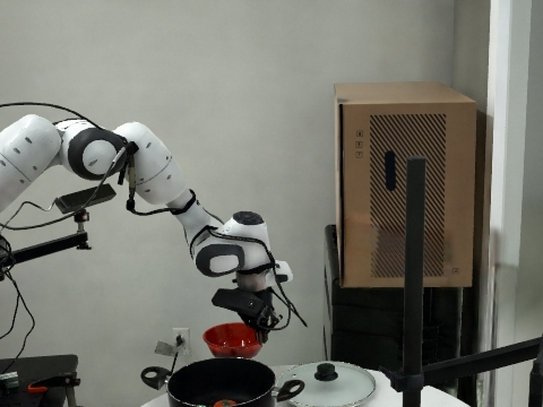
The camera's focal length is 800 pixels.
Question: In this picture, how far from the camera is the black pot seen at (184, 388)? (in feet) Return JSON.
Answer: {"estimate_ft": 6.2}

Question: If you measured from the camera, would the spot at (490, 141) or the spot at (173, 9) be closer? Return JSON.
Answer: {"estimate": "spot at (490, 141)"}

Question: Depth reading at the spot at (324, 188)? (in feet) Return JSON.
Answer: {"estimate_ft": 9.1}

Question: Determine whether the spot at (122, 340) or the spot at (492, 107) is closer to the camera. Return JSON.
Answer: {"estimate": "spot at (492, 107)"}

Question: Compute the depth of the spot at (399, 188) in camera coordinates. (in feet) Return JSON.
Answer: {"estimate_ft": 6.6}

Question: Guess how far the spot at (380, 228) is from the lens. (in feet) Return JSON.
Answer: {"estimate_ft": 6.7}

